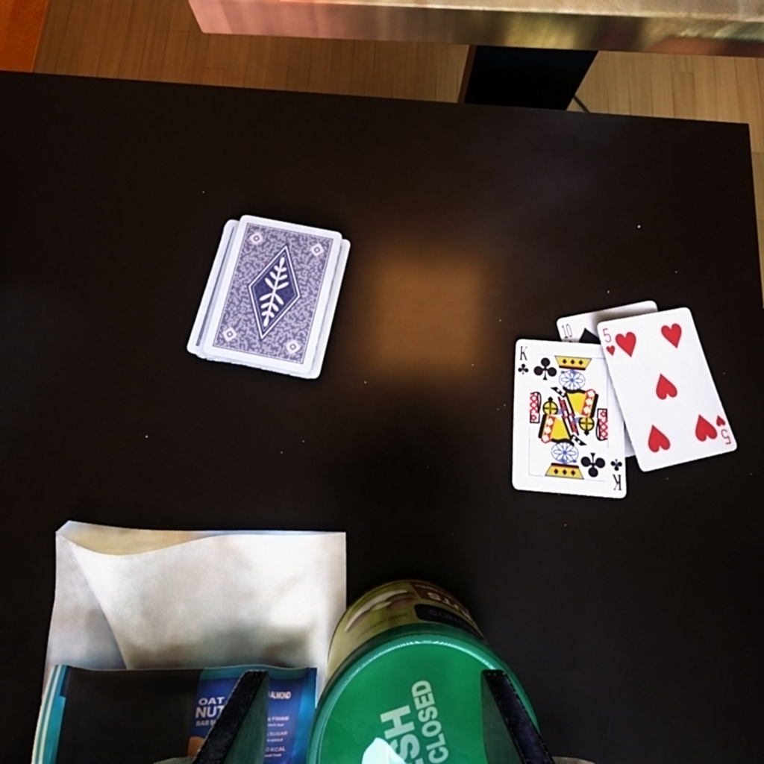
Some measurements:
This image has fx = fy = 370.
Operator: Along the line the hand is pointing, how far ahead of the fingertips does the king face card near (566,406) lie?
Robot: 9.9 cm
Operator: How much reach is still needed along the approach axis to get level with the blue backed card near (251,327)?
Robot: 8.8 cm
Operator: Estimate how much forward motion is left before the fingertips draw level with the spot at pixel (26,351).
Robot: 10.3 cm
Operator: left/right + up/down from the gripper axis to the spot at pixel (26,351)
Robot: left by 21.7 cm; up by 12.6 cm
